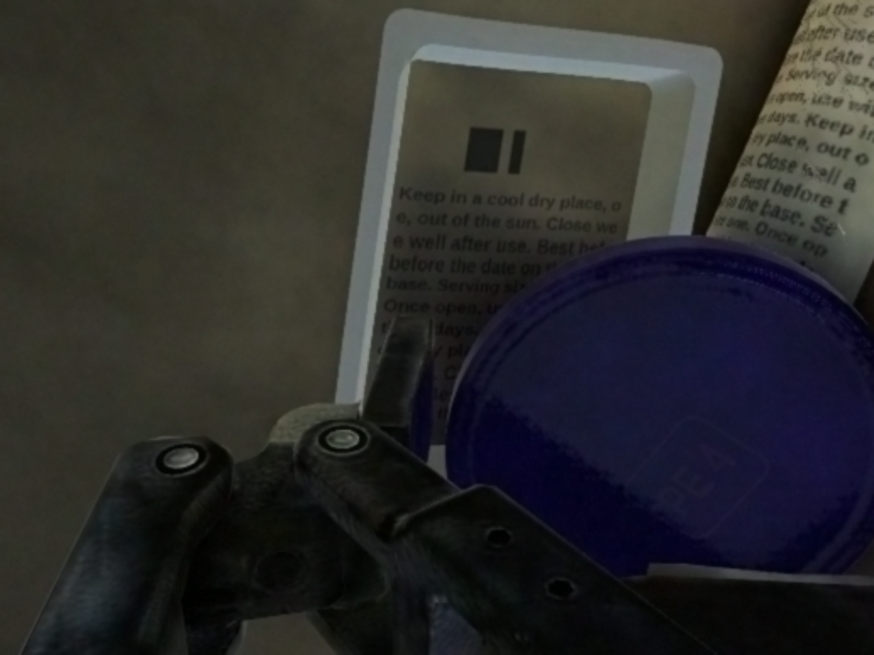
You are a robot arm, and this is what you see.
- How far in front of the end effector tip, along its axis, is the spot at (x=346, y=31)? Reply in plain English.
- The spot at (x=346, y=31) is 2.4 cm ahead.
- How much should the hand move in the plane normal to the approach direction to point right at the spot at (x=346, y=31)? Reply in plain English.
- Move 6.2 cm to the left and 5.2 cm up.
